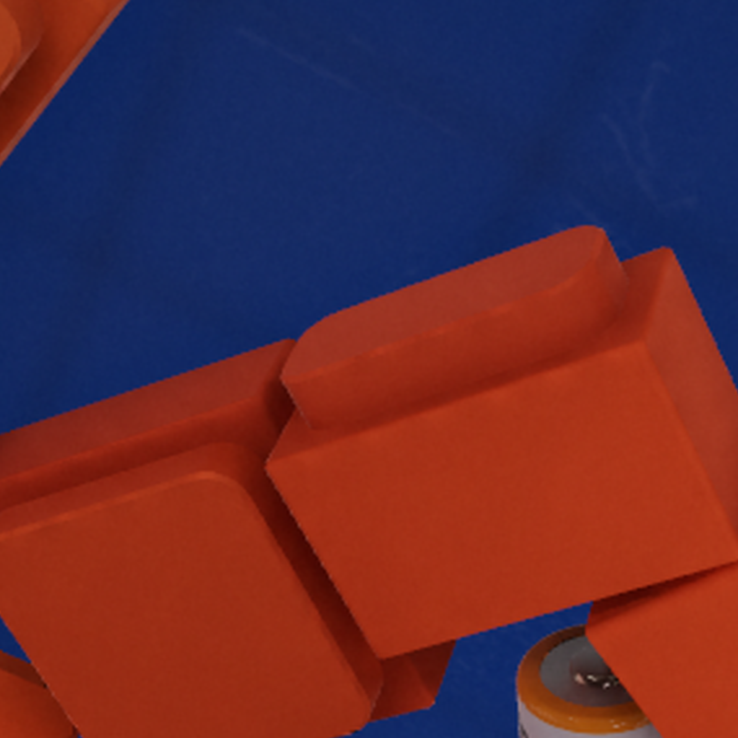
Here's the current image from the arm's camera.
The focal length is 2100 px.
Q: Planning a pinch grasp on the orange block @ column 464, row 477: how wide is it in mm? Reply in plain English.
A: I'd say 34 mm.
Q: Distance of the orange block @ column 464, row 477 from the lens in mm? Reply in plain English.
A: The depth is 153 mm.
